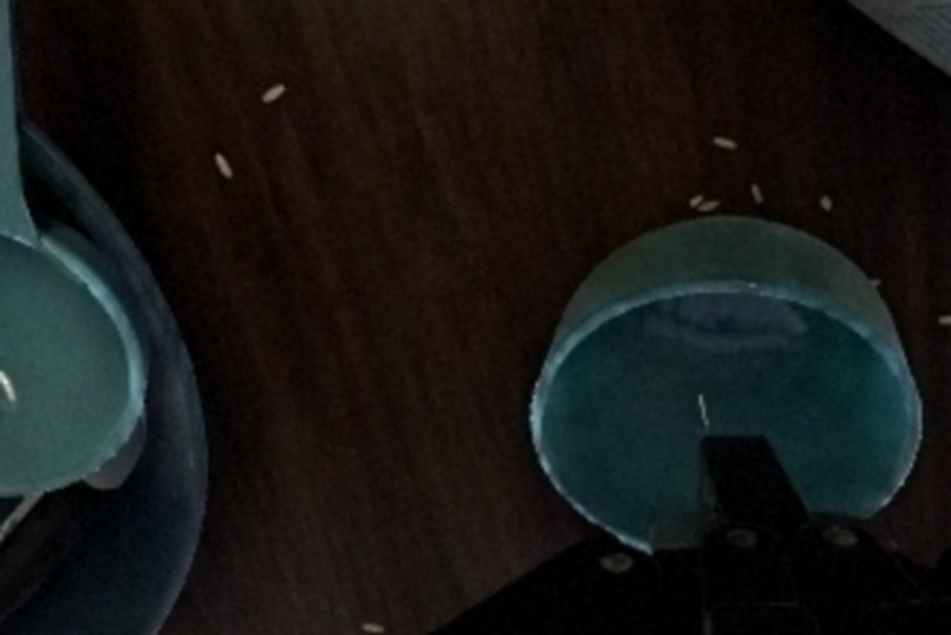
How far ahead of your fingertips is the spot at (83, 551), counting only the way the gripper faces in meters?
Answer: 0.058
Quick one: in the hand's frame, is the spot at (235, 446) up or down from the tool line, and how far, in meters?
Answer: 0.029 down
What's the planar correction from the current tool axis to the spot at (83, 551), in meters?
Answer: 0.158 left; 0.047 down
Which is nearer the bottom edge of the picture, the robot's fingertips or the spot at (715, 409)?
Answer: the robot's fingertips
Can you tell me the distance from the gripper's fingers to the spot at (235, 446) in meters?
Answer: 0.155
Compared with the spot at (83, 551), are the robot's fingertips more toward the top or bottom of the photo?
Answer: top
